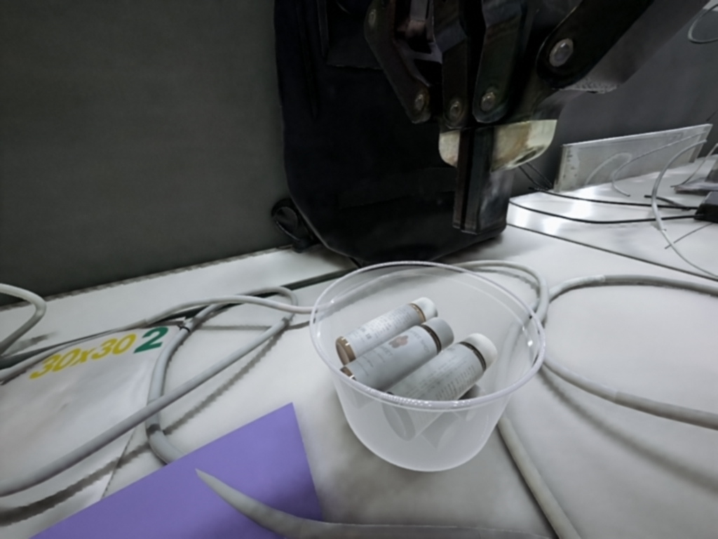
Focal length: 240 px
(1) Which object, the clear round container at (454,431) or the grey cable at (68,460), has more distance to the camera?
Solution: the grey cable
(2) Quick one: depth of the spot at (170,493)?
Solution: Around 0.12m.
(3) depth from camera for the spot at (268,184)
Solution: 0.40m or so.
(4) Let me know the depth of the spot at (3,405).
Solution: Around 0.18m.
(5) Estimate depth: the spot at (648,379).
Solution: Looks like 0.16m.
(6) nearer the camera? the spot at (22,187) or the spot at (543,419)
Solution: The spot at (543,419).
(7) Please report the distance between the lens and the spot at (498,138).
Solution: Estimated at 0.08m.
